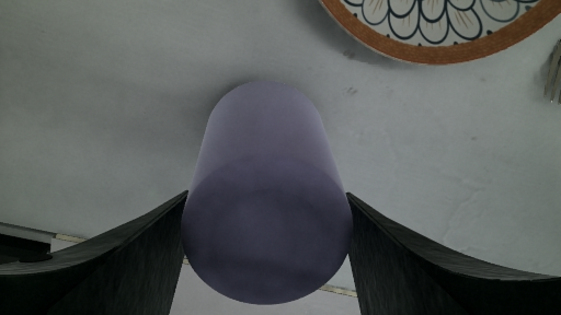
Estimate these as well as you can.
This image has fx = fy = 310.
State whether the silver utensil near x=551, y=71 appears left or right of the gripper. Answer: Right
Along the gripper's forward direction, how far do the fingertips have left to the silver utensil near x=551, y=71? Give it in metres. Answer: About 0.116 meters
